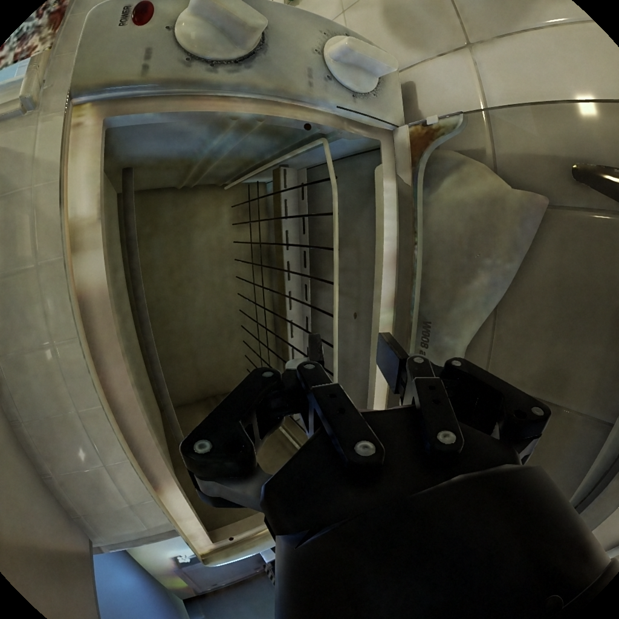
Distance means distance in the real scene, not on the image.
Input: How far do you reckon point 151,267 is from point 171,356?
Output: 10.6 centimetres
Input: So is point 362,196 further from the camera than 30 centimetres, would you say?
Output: no
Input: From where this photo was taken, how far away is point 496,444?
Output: 7.0 centimetres
